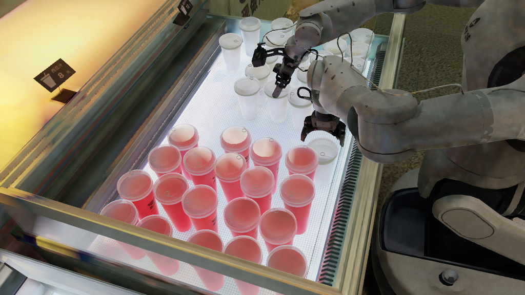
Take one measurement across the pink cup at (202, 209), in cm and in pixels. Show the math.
Actual size ≈ 8.3 cm
Edges: (183, 209), (216, 209)
Size in the image = 216 - 183 = 33 px
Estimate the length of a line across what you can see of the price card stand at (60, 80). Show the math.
Actual size ≈ 9.4 cm
Edges: (48, 91), (74, 69)
Size in the image = sqrt((74 - 48)^2 + (91 - 69)^2) = 34 px
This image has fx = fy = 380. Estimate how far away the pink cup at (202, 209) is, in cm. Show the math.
Distance from the camera = focal length * actual size / size in the image = 380 * 8.3 / 33 = 95.6 cm
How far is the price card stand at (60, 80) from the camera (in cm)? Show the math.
Distance from the camera = focal length * actual size / size in the image = 380 * 9.4 / 34 = 105.1 cm
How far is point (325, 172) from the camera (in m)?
1.13
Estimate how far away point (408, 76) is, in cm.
242.4
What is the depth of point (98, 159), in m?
1.19
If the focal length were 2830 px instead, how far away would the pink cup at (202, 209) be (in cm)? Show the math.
Distance from the camera = focal length * actual size / size in the image = 2830 * 8.3 / 33 = 711.8 cm
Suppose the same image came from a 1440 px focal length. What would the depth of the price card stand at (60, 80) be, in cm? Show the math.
Distance from the camera = focal length * actual size / size in the image = 1440 * 9.4 / 34 = 398.1 cm
